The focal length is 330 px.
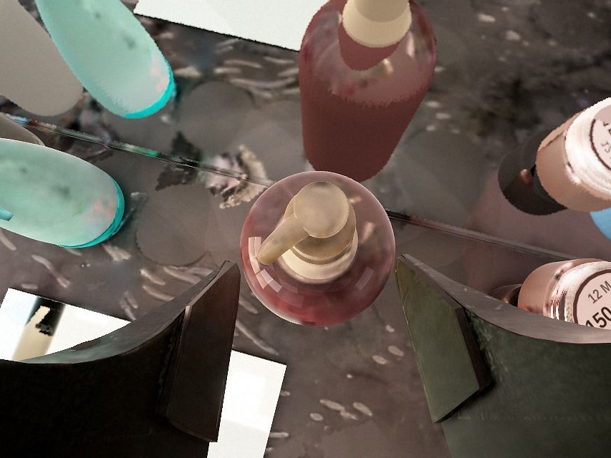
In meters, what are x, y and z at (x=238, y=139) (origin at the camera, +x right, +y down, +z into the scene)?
(-0.053, -0.071, 0.257)

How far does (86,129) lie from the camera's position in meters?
0.34

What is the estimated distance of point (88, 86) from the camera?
0.782 feet

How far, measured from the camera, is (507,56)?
0.12 m

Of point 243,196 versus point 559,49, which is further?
point 243,196

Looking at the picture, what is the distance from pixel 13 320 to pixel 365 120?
1.274 feet

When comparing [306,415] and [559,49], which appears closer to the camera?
[559,49]

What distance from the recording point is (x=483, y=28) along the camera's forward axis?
11.3 centimetres

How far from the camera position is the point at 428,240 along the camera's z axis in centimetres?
33.7

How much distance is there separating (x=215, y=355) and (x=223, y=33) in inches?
5.47

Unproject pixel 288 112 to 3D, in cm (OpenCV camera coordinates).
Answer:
(-1.1, -7.2, 20.0)

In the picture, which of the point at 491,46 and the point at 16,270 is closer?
the point at 491,46

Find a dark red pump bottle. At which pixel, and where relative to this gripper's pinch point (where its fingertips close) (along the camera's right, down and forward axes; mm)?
(339, 270), offset (14, 10, 26)

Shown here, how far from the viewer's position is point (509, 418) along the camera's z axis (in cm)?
7.1

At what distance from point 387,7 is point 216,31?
78mm

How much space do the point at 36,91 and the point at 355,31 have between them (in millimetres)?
287

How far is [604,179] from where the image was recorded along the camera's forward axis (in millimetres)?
179

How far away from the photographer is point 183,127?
0.864 feet
